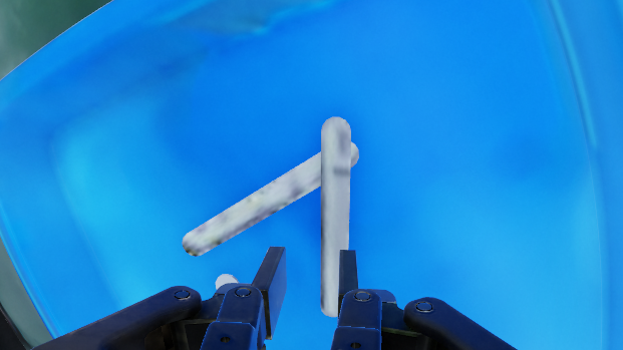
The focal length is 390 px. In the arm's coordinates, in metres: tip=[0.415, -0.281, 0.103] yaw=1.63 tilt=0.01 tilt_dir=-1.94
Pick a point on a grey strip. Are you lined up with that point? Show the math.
Grey strip: pixel (334, 197)
Where the gripper would land: (317, 247)
Error right in the picture ~ 0.008 m
Error up in the picture ~ 0.027 m
Picture right, in the arm's axes = (cos(yaw), sin(yaw)) = (cos(1.63), sin(1.63)) = (-0.059, 0.998)
Picture up, in the arm's axes = (-sin(yaw), cos(yaw)) = (-0.998, -0.059)
Move = error right * picture right + error up * picture up = 0.008 * (-0.059, 0.998) + 0.027 * (-0.998, -0.059) = (-0.027, 0.006) m
Target = tip + move = (0.415, -0.281) + (-0.027, 0.006) = (0.388, -0.275) m
Distance to move = sqrt((-0.027)**2 + 0.006**2) = 0.028 m
Lined up (within 0.02 m)? 0.028 >= 0.02, so no
